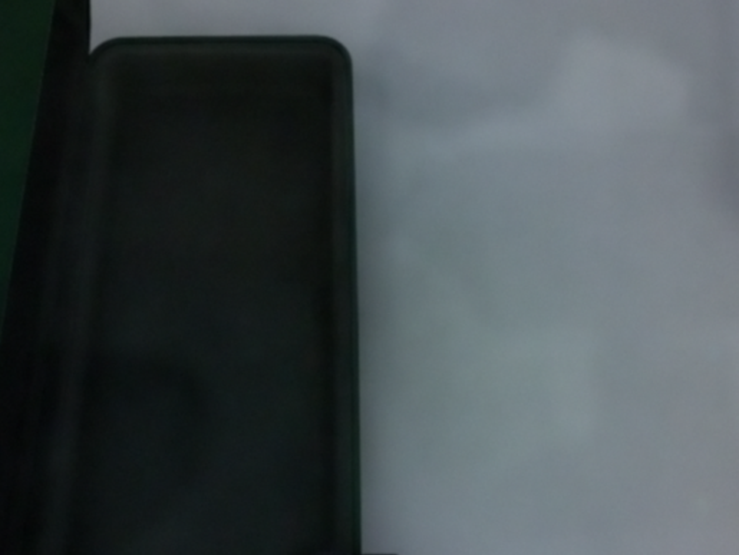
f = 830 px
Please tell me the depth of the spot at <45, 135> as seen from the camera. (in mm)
192 millimetres.
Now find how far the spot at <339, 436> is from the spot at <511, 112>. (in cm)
12.1 centimetres.
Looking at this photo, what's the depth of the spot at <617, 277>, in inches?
8.7 inches.
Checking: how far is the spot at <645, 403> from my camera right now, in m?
0.207 metres.
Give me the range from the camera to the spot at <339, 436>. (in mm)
168 millimetres.
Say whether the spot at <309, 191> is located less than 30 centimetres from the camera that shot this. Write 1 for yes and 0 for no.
1
